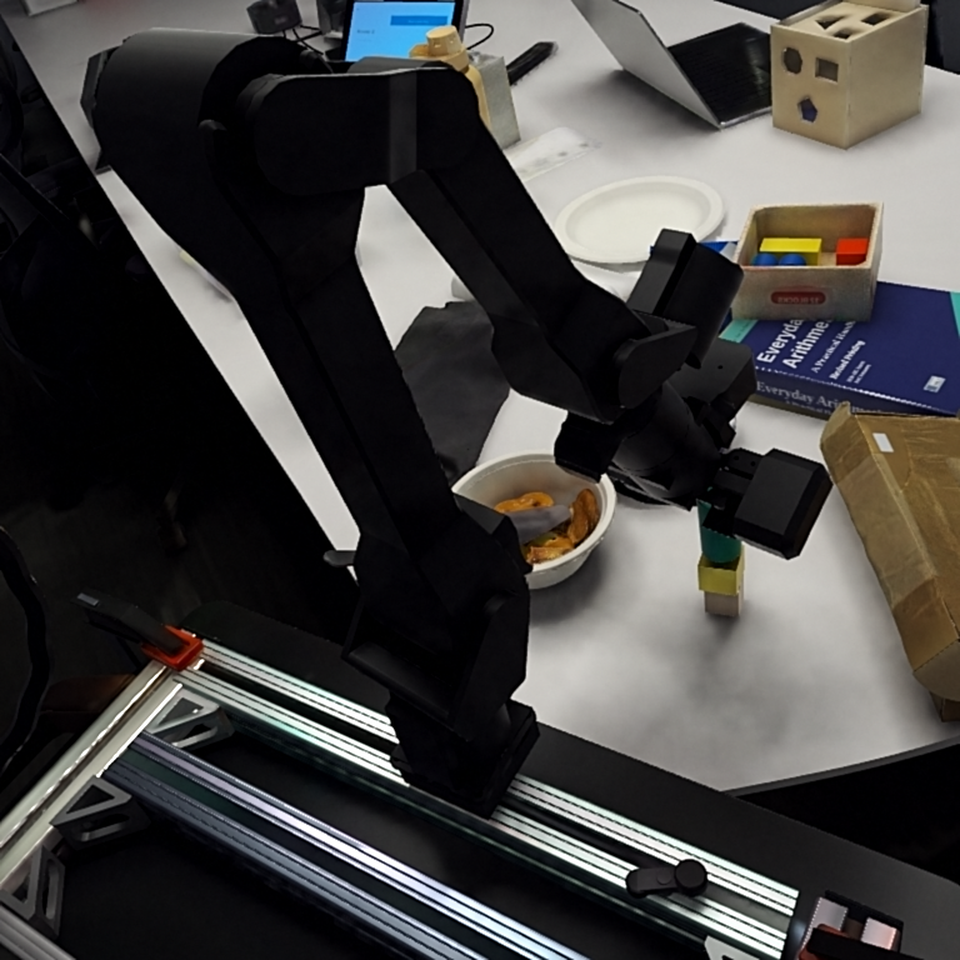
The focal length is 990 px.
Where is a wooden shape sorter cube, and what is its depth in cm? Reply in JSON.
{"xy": [874, 99], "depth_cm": 131.3}
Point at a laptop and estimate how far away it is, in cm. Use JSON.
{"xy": [691, 68], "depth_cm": 162.7}
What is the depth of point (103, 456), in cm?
238.2
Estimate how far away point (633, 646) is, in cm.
78.9
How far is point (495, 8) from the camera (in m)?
2.13
